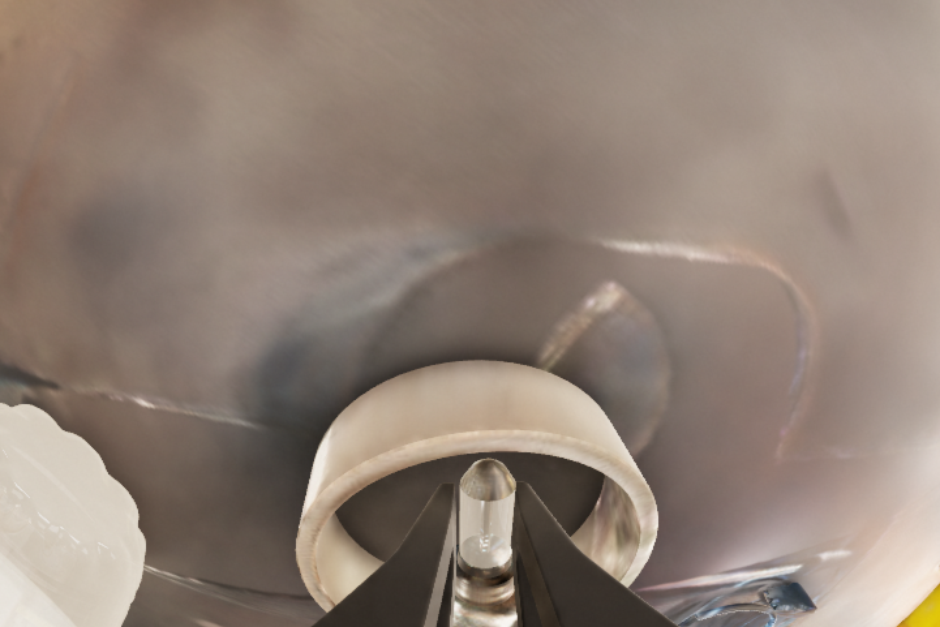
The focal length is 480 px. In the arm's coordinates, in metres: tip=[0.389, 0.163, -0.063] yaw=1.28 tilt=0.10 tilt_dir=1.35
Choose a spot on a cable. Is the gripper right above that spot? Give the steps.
Cable: at (797, 600)
Going straight down, the gripper lands at: (474, 451)
Error right in the picture ≈ 0.158 m
Error up in the picture ≈ -0.120 m
Picture right, in the arm's axes = (cos(yaw), sin(yaw)) = (cos(1.28), sin(1.28)) = (0.287, 0.958)
Picture up, in the arm's axes = (-sin(yaw), cos(yaw)) = (-0.958, 0.287)
Move = error right * picture right + error up * picture up = 0.158 * (0.287, 0.958) + (-0.120) * (-0.958, 0.287) = (0.160, 0.117) m
Goal = tip + move = (0.389, 0.163) + (0.160, 0.117) = (0.549, 0.280) m
Distance to move = sqrt(0.160^2 + 0.117^2) = 0.198 m
Lined up (within 0.02 m)? 0.198 >= 0.02, so no
